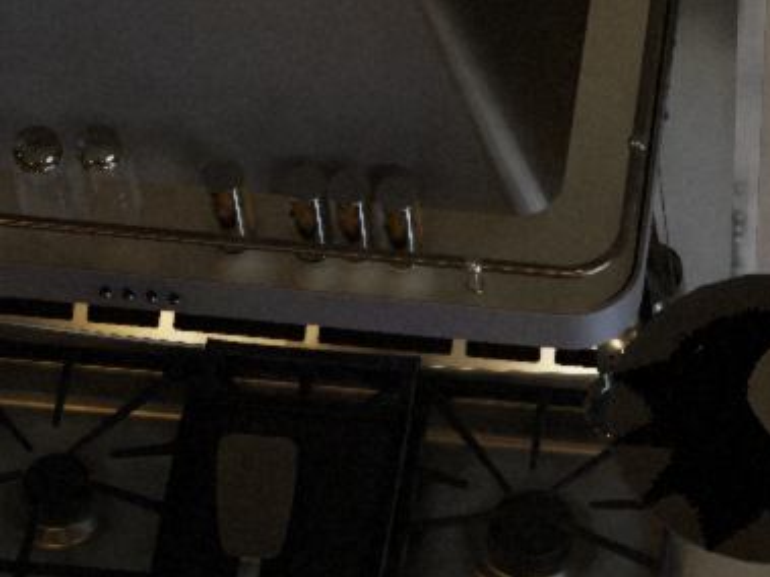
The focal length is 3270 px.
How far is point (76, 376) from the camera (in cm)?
335.0
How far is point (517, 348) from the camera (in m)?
3.338
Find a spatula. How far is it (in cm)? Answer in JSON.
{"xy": [248, 478], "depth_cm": 315.9}
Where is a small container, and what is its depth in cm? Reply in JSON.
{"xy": [344, 220], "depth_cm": 241.0}
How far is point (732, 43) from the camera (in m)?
2.938
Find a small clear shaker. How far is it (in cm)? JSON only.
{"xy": [106, 202], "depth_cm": 243.6}
